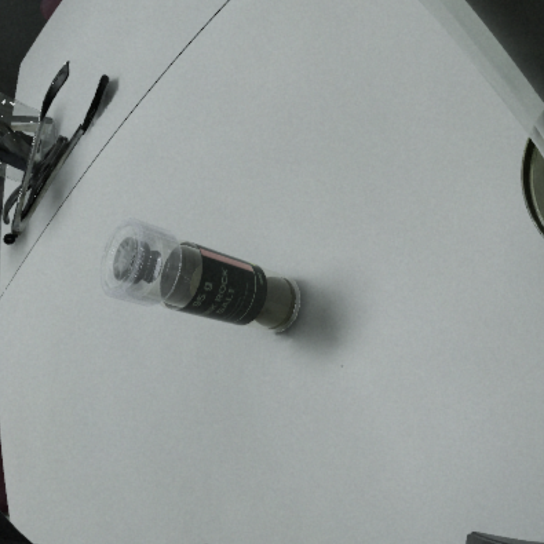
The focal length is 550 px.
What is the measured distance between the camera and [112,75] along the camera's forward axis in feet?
2.468

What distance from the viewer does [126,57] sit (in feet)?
2.412

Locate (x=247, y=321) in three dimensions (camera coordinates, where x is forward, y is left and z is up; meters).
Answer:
(0.358, 0.016, -0.032)

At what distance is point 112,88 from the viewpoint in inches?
28.92

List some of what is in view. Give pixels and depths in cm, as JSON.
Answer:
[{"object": "clear spice shaker", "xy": [149, 280], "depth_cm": 29.6}]

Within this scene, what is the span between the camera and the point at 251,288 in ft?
1.136

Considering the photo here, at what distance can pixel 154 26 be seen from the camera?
69.5 centimetres

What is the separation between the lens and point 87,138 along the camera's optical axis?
2.453ft

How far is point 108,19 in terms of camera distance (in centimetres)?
85.6

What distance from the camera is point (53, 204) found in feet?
2.556
